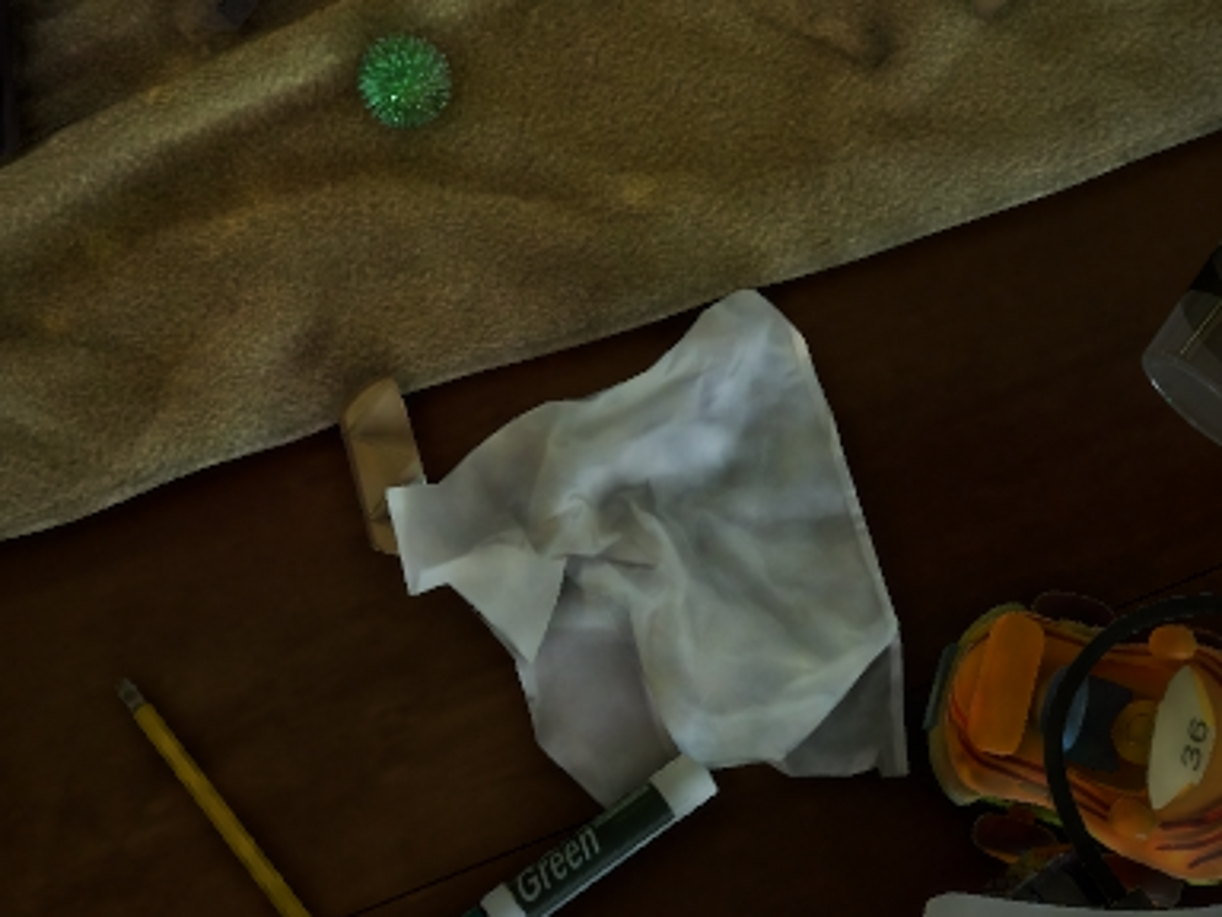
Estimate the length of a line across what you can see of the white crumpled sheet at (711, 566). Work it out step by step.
Actual size ~ 15.0 cm
Edge pixels: (496, 633), (863, 519)
Size in the image = sqrt((863 - 496)**2 + (633 - 519)**2) = 384 px
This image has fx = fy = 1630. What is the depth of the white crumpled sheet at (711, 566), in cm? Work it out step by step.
Depth = focal length * actual size / size in the image = 1630 * 15.0 / 384 = 63.7 cm
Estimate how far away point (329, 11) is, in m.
0.692
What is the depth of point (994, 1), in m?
0.684
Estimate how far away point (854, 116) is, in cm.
67.6
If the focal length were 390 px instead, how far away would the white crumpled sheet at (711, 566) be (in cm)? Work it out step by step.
Depth = focal length * actual size / size in the image = 390 * 15.0 / 384 = 15.2 cm
